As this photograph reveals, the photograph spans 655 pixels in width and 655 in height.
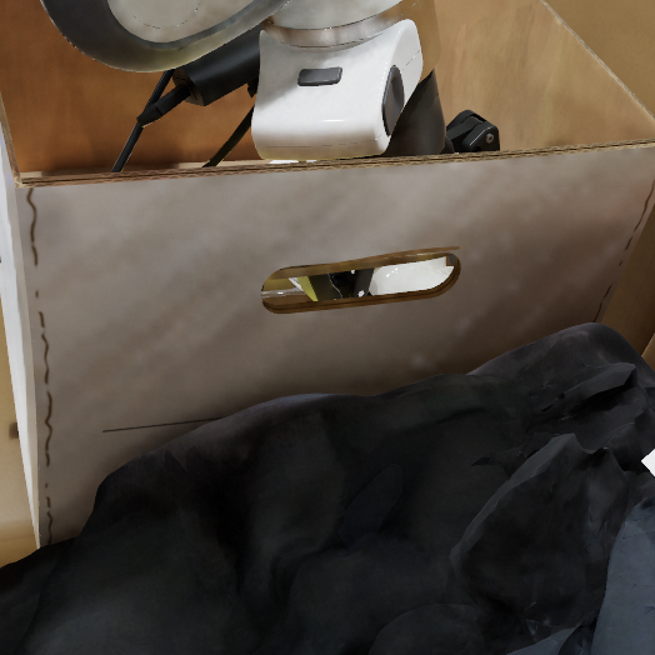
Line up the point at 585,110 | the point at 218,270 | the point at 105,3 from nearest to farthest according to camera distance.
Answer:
the point at 105,3 → the point at 218,270 → the point at 585,110

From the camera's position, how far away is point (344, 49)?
0.486m

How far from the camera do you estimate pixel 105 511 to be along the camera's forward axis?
0.479 meters

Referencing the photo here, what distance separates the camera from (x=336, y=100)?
0.474m

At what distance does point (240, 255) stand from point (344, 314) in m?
0.069

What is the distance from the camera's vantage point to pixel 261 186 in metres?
0.433

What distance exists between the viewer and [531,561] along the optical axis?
0.354 meters

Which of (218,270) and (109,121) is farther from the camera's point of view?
(109,121)

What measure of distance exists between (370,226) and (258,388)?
4.13 inches

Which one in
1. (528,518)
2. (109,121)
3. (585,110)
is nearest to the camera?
(528,518)

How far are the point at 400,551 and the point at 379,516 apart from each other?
31 mm

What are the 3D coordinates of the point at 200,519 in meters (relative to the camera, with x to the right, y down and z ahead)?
(-0.058, 0.088, 0.463)

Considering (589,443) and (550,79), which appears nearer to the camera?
(589,443)

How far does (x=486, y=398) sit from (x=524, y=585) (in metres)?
0.128

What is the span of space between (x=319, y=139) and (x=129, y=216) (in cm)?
10.1

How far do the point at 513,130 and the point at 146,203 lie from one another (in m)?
0.301

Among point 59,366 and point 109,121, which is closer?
point 59,366

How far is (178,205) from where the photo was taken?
1.398 ft

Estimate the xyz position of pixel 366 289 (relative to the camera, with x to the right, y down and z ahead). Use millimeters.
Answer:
(24, -23, 614)

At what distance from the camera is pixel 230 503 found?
0.448 m

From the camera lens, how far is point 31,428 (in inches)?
20.37

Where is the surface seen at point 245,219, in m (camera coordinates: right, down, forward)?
(-0.035, -0.046, 0.441)

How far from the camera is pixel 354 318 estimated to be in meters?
0.502
